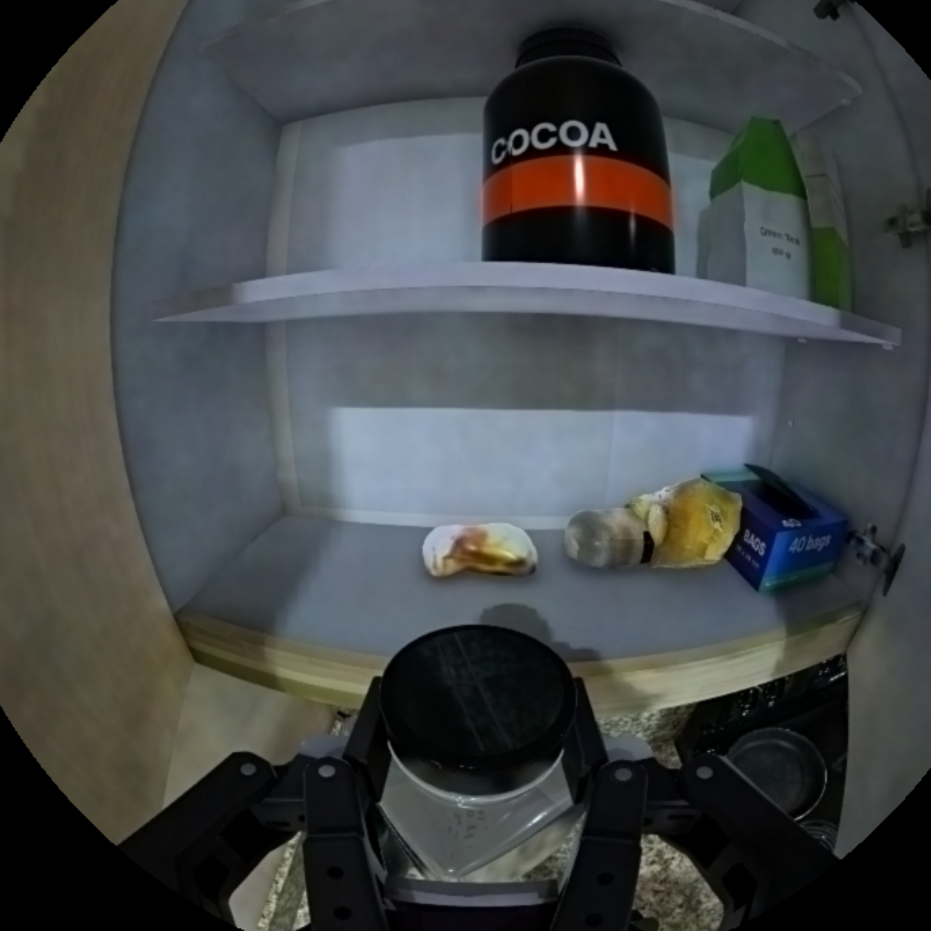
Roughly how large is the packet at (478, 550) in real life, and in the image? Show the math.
True size ≈ 12.8 cm
Edges: (423, 550), (534, 550)
Size in pixels = 534 - 423 = 111 px
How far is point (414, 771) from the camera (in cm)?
7.1
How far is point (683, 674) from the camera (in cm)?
26.3
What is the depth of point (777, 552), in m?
0.33
